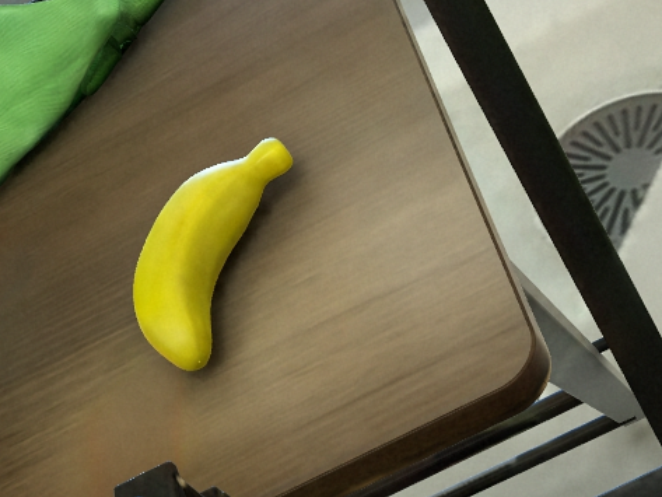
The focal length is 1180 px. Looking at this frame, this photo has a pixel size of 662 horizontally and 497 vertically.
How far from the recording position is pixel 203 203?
43.7cm

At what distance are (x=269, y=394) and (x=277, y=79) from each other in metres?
0.162

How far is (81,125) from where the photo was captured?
56.5 cm

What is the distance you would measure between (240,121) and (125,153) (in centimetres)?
6.2

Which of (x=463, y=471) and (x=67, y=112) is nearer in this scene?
(x=67, y=112)

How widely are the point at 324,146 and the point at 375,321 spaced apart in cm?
9.6

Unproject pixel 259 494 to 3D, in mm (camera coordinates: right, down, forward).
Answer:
(-23, 79, 380)

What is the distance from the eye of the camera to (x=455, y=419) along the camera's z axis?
0.364 metres

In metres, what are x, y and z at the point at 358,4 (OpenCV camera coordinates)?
(0.012, -0.106, 0.513)

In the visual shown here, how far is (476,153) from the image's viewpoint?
4.762ft

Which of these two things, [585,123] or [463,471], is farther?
[585,123]

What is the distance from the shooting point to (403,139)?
447 mm

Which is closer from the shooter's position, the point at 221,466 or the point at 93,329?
the point at 221,466

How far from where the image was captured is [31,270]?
0.514m

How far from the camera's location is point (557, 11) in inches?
60.46

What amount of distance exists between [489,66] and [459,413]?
13.89 inches

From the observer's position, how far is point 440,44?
63.47 inches
